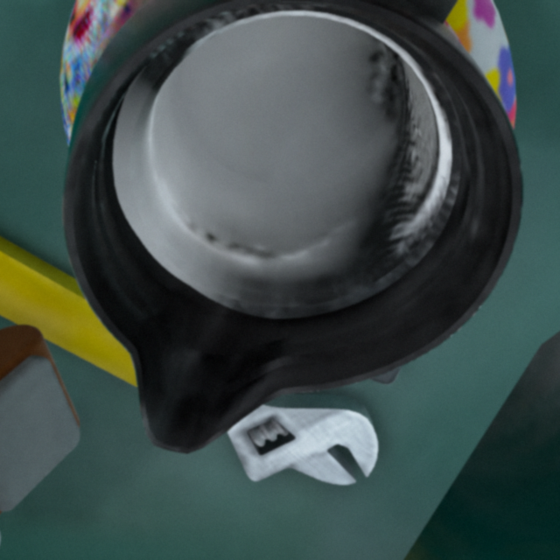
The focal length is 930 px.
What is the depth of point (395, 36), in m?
0.188
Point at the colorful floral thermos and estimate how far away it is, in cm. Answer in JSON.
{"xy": [244, 361], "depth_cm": 21.7}
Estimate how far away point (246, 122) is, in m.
0.259
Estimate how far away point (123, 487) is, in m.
0.390
